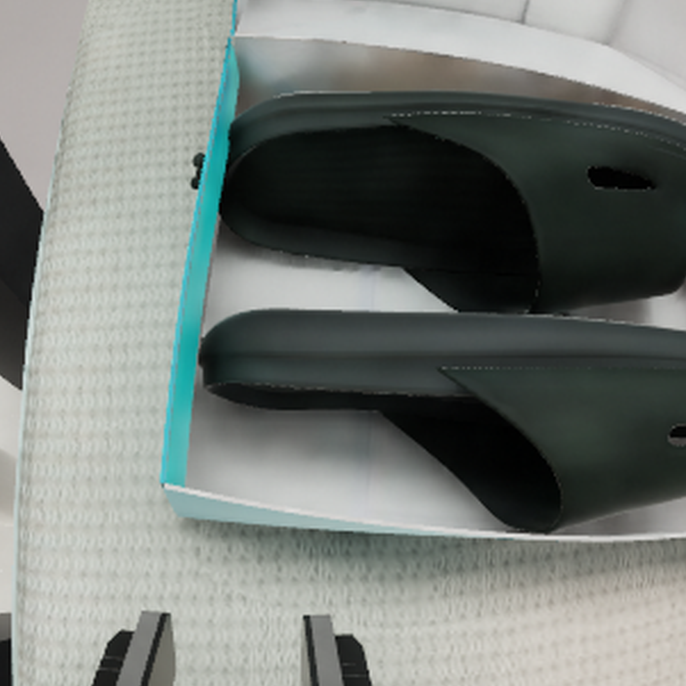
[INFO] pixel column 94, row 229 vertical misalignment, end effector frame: 9.9 centimeters up
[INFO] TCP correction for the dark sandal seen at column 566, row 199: 13.6 centimeters right, 11.6 centimeters up
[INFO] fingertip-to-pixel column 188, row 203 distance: 27.4 centimeters
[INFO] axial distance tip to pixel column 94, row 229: 23.8 centimeters
